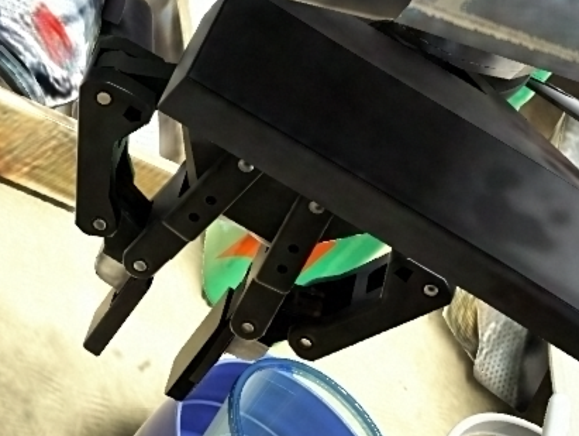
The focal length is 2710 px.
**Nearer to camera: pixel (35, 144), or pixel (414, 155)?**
pixel (414, 155)

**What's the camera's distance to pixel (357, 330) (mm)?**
854

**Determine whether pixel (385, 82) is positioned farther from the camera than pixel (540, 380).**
Nope.

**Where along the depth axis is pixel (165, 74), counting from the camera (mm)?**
822

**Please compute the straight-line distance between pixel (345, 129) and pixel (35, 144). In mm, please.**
344

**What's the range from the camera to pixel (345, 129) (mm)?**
716

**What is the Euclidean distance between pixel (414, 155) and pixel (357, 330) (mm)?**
142

